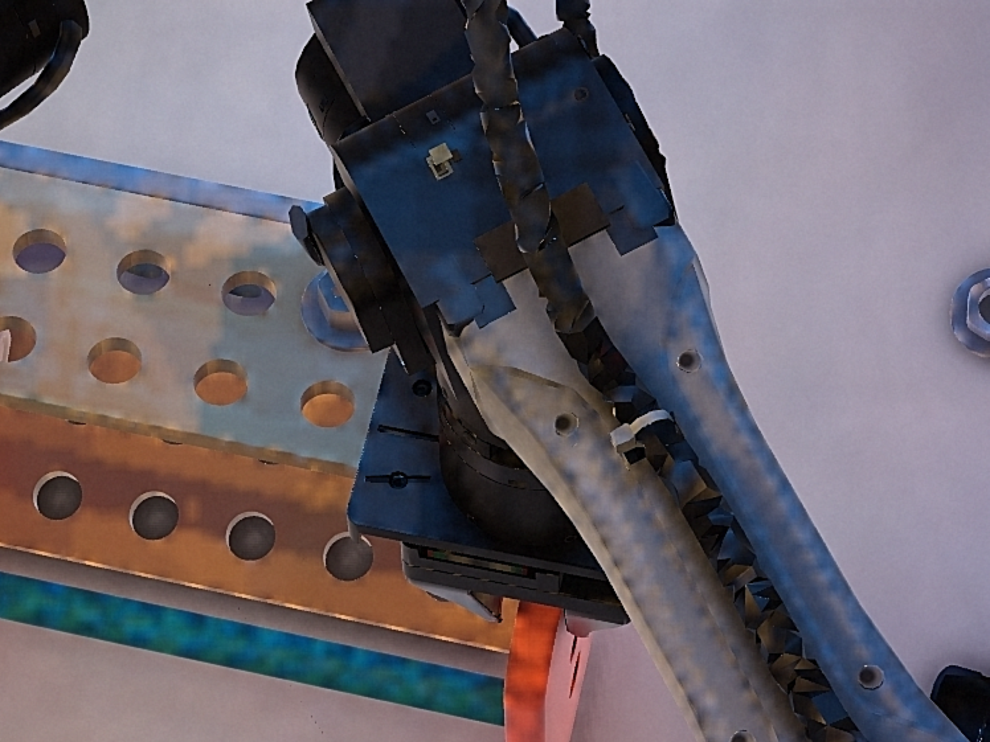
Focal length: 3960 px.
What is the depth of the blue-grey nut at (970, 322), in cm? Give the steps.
Physical span: about 2.6 cm
Edge pixels: (970, 276), (970, 350)
Span in pixels = 350 - 276 = 74 px
Distance = focal length * physical span / span in pixels = 3960 * 2.6 / 74 = 139.1 cm
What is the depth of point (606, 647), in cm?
137.0
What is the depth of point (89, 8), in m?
1.435
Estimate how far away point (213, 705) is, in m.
1.379
